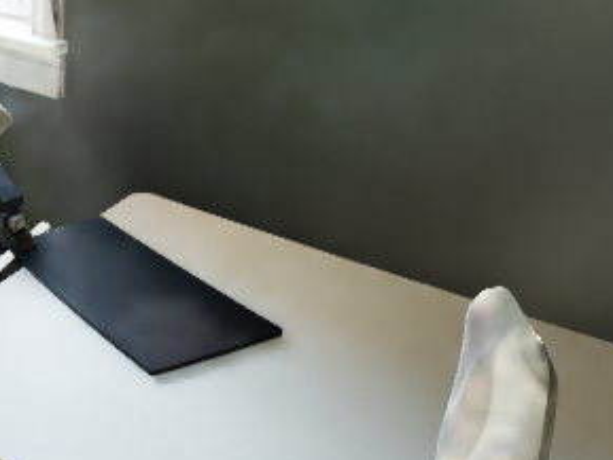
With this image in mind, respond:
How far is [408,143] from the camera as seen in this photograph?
61.1cm

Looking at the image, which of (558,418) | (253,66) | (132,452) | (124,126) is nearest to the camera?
(132,452)

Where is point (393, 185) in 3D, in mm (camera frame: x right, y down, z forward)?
(100, -51, 641)

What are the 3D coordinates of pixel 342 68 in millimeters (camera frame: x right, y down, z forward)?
(40, -174, 591)

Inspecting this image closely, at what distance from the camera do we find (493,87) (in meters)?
0.556

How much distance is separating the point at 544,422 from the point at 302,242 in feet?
1.518

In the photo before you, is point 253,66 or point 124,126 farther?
point 124,126

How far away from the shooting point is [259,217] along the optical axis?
27.95 inches

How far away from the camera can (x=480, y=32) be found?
53.3cm

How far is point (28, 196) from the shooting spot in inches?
31.94

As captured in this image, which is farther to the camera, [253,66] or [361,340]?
[253,66]

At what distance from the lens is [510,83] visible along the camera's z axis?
549 millimetres

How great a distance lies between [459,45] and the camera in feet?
1.789

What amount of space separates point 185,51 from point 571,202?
48.1 centimetres

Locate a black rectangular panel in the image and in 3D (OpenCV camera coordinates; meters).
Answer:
(124, 312), at (-0.177, 0.083, 0.527)

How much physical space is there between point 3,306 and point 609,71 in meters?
0.663

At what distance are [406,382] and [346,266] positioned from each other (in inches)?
7.51

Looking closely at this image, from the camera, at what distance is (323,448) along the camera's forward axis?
0.451m
